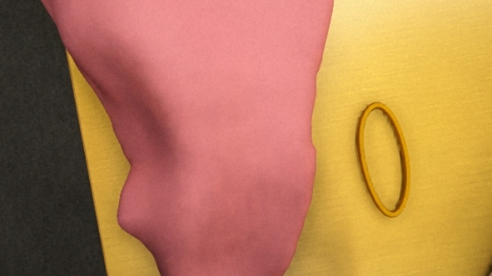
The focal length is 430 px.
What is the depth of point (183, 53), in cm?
15.9
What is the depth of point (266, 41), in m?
0.184
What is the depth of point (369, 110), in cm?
23.7
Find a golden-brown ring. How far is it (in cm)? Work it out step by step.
Position in the image: (359, 131)
Edges: (372, 102), (395, 216)
Span in the image = √((395 − 372)² + (216 − 102)²) = 116 px
Real span ≈ 6.5 cm
Depth = focal length × real span ÷ span in the image = 430 × 6.5 ÷ 116 = 24.1 cm
